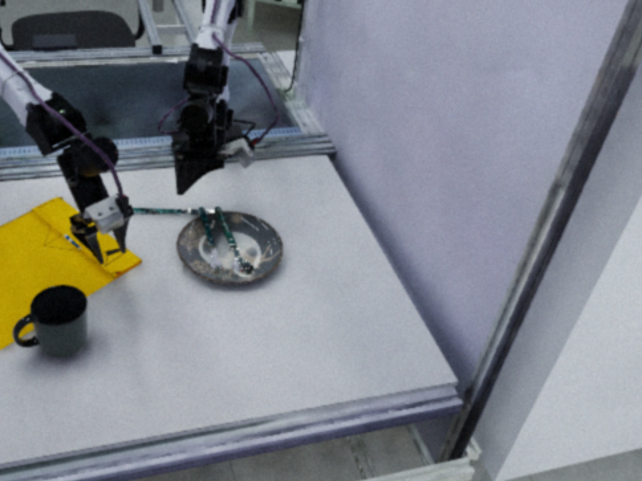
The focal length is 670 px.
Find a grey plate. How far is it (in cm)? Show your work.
Pixel: (257, 245)
Opposite edges: (176, 247), (282, 247)
Span in pixels = 282 - 176 = 106 px
Real span ≈ 21.6 cm
Distance from the camera = focal length * real span / span in pixels = 670 * 21.6 / 106 = 136.5 cm
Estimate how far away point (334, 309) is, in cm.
128.4
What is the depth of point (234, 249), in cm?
136.6
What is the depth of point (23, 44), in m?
2.69
